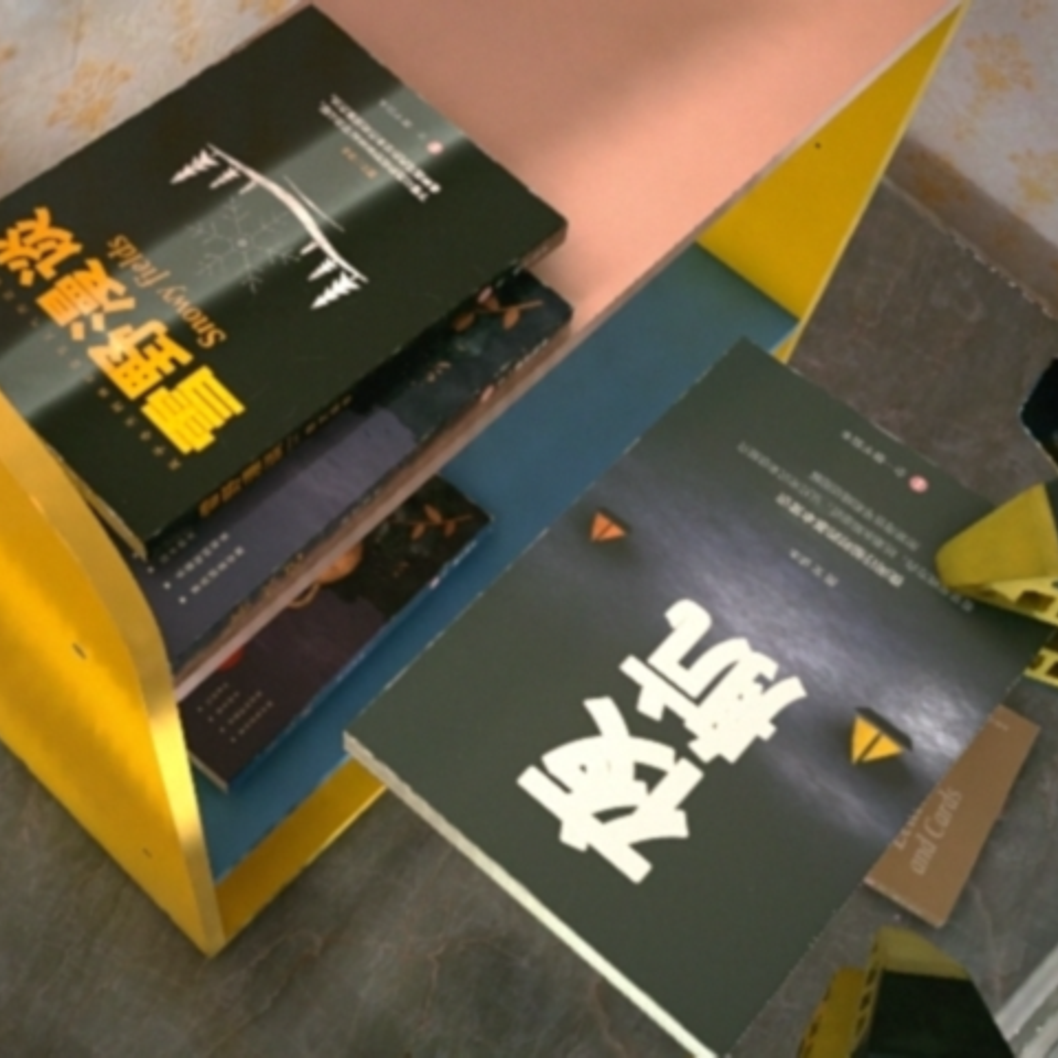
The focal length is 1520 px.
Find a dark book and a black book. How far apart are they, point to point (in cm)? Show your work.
Dark book: pixel (463, 378), depth: about 55.8 cm
Black book: pixel (759, 642), depth: about 48.3 cm
Offset across the image: about 12.9 cm
Depth offset = 55.8 - 48.3 = 7.5 cm
Straight-line distance = sqrt(offset across the image^2 + depth offset^2) = sqrt(12.9^2 + 7.5^2) = 14.9 cm
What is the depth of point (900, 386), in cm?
107.6
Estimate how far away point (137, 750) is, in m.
0.57
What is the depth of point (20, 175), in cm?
87.9
